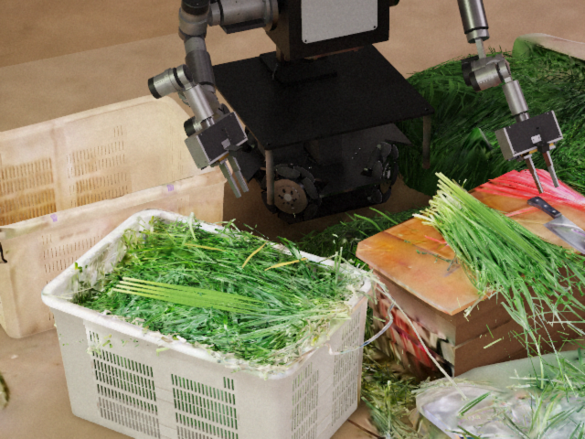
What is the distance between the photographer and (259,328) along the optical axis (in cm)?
435.1

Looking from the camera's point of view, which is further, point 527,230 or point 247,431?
point 527,230

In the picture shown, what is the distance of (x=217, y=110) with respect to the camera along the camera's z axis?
4.74 meters

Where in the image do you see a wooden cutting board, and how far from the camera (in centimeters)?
(404,262), 466.3 centimeters

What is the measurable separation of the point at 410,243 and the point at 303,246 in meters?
0.50

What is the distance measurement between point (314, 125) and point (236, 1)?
42.0 centimetres

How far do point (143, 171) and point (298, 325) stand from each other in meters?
1.16

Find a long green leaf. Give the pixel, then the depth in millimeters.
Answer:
[509, 234], 4639 millimeters

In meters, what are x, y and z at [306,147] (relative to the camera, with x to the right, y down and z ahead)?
(0.040, -0.203, 5.423)

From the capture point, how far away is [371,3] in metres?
5.06

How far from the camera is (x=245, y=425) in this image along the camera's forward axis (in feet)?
14.22

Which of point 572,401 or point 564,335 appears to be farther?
point 564,335

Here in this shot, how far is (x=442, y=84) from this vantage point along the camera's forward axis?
5.66 meters

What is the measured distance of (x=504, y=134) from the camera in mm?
4758

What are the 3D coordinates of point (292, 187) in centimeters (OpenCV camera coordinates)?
(-0.1, -8.9, 528.2)

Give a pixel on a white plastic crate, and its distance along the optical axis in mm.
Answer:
(269, 406), 4260 mm

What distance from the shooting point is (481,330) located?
462.5cm

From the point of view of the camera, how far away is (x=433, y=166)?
546.0 centimetres

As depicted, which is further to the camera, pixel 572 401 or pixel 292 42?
pixel 292 42

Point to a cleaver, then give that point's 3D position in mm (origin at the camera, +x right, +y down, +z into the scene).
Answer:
[564,227], at (675, 19, 4768)

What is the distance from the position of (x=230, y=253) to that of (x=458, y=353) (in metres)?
0.59
